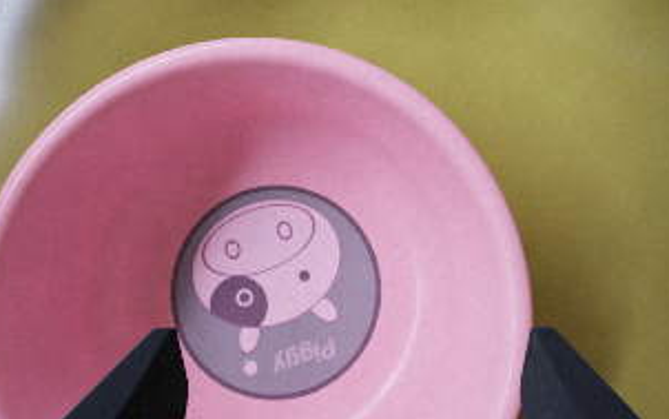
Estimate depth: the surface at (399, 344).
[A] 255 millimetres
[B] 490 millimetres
[B]
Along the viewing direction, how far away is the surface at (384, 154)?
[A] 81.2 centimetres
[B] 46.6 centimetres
[B]
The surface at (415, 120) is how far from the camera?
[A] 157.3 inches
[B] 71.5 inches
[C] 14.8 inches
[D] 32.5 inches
[C]
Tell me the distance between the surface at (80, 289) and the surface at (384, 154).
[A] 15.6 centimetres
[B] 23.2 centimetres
[B]
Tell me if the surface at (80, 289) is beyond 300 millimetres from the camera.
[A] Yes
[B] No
[A]
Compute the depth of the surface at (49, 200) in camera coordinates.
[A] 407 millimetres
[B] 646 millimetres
[A]
